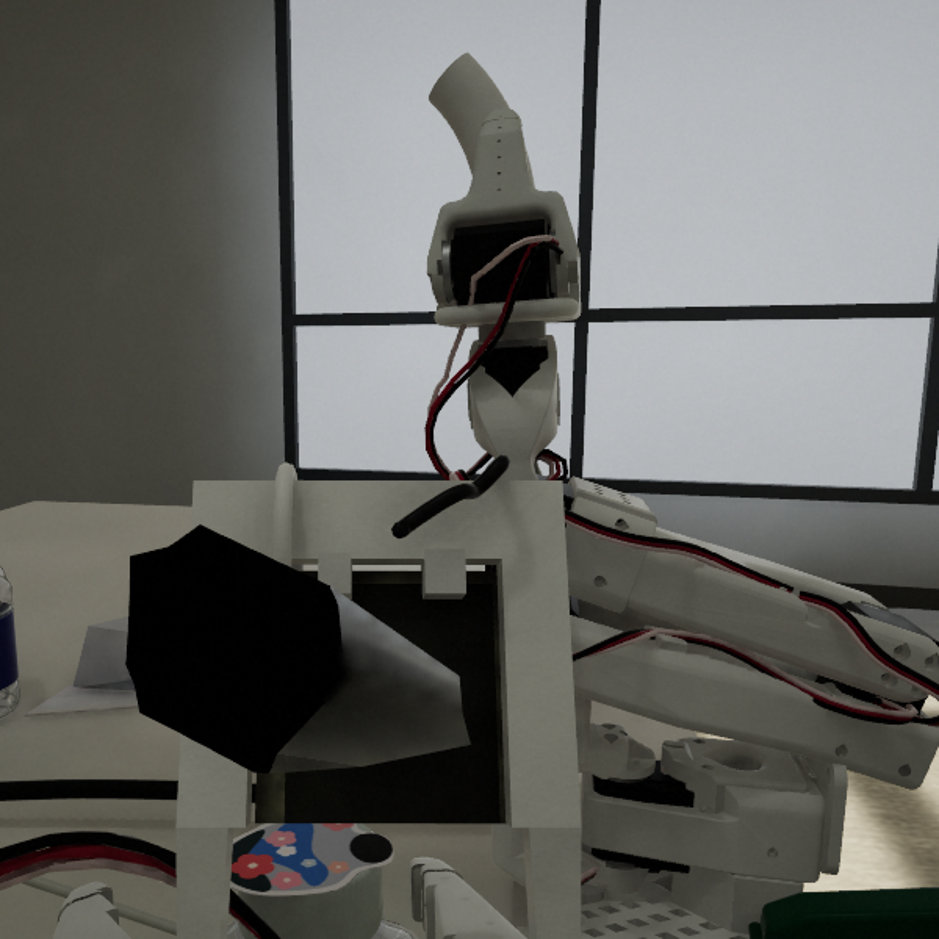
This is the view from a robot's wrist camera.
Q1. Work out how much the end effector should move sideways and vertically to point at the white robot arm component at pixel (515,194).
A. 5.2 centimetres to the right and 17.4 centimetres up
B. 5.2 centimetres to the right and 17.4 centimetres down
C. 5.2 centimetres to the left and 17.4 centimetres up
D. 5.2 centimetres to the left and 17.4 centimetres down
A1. A.

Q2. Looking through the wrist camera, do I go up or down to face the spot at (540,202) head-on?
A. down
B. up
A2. B.

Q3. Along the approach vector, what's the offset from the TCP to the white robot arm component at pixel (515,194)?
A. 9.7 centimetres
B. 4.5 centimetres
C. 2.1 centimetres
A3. A.

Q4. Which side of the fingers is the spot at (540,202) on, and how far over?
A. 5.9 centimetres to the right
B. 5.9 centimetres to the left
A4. A.

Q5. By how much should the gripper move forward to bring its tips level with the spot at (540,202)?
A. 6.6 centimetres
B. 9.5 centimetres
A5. B.

